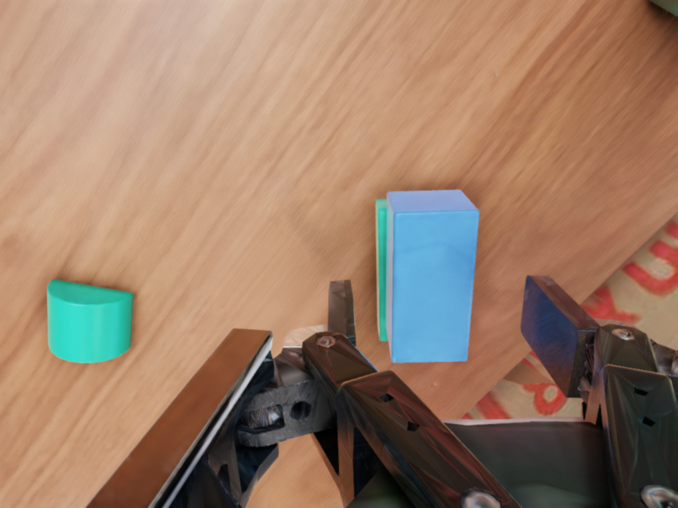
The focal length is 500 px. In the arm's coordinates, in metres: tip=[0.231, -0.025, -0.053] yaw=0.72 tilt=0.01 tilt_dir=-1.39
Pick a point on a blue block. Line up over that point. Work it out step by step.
Blue block: at (437, 327)
Where the gripper would land: (429, 288)
Error right in the picture ≈ 0.003 m
Error up in the picture ≈ -0.015 m
Picture right, in the arm's axes = (cos(yaw), sin(yaw)) = (cos(0.72), sin(0.72)) = (0.752, 0.659)
Picture up, in the arm's axes = (-sin(yaw), cos(yaw)) = (-0.659, 0.752)
Move = error right · picture right + error up · picture up = 0.003 · (0.752, 0.659) + (-0.015) · (-0.659, 0.752) = (0.012, -0.009) m
New position = tip + move = (0.231, -0.025) + (0.012, -0.009) = (0.243, -0.034) m
Length of the move = √(0.012² + (-0.009)²) = 0.015 m
Lined up to begin with (within 0.02 m)? 0.015 < 0.02, so yes
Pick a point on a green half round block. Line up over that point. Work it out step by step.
Green half round block: at (78, 338)
Where the gripper would land: (429, 288)
Error right in the picture ≈ -0.145 m
Error up in the picture ≈ -0.032 m
Picture right, in the arm's axes = (cos(yaw), sin(yaw)) = (cos(0.72), sin(0.72)) = (0.752, 0.659)
Picture up, in the arm's axes = (-sin(yaw), cos(yaw)) = (-0.659, 0.752)
Move = error right · picture right + error up · picture up = -0.145 · (0.752, 0.659) + (-0.032) · (-0.659, 0.752) = (-0.088, -0.120) m
New position = tip + move = (0.231, -0.025) + (-0.088, -0.120) = (0.143, -0.145) m
Length of the move = √((-0.088)² + (-0.120)²) = 0.149 m
Lined up to begin with (within 0.02 m)? 0.149 ≥ 0.02, so no
